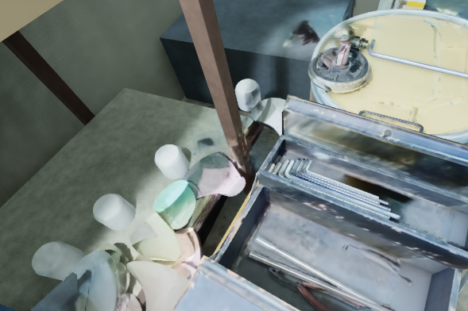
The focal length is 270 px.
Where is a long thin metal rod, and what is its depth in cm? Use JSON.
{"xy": [298, 274], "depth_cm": 51.3}
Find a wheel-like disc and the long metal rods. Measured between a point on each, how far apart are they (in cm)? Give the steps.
Wheel-like disc: at (346, 65), depth ~ 52.7 cm
Long metal rods: at (356, 293), depth ~ 49.2 cm
Offset in the image plane ~ 43.6 cm
Depth offset = 52.7 - 49.2 = 3.5 cm
Distance = sqrt(offset in the image plane**2 + depth offset**2) = sqrt(43.6**2 + 3.5**2) = 43.7 cm
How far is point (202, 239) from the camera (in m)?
0.990
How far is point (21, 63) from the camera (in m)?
0.743
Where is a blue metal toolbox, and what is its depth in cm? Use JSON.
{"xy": [318, 229], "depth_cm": 57.3}
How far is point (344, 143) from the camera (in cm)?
48.6
